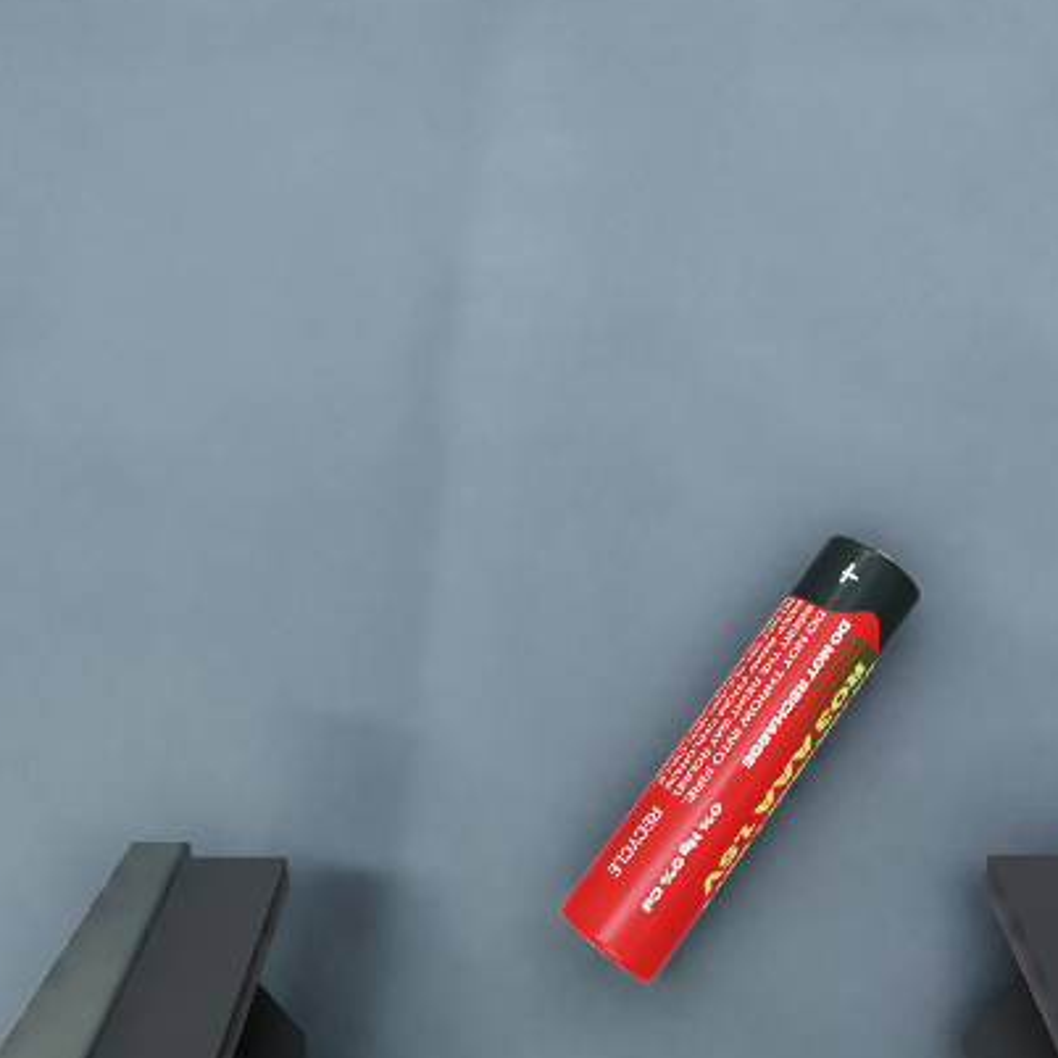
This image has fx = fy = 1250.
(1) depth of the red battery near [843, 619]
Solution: ~11.3 cm
